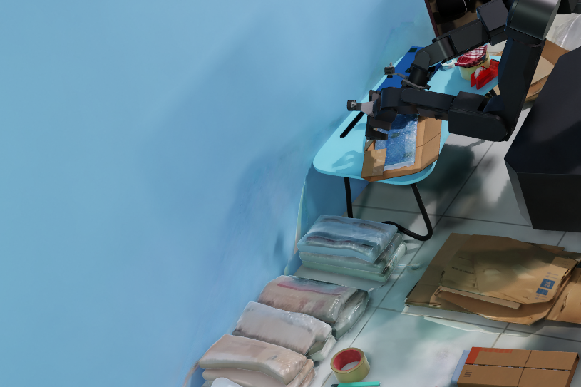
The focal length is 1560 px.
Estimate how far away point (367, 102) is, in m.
4.473
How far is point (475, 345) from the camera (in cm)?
419.3
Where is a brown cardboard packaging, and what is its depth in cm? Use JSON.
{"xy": [371, 162], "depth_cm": 452.4}
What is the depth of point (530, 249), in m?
4.316
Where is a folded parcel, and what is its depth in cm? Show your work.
Location: (477, 374)
Edges: (455, 367), (573, 374)
Size in the image = sqrt((573 - 455)**2 + (374 - 367)**2) = 118 px
Real size ~ 31.3 cm
Distance = focal length * real size / size in the image = 1560 * 31.3 / 118 = 413.8 cm
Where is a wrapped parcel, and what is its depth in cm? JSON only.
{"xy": [299, 341], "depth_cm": 432.1}
